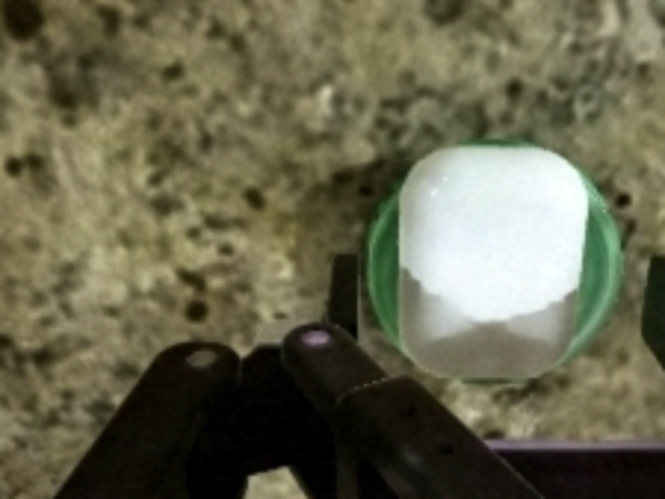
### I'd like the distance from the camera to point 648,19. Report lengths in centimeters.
17.0 centimeters.

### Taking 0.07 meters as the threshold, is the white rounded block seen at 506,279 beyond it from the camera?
Yep.

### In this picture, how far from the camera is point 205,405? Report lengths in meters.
0.107 meters.

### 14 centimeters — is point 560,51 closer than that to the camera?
Nope.

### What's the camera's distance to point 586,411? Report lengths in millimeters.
217 millimeters.

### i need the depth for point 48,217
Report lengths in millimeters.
205 millimeters.

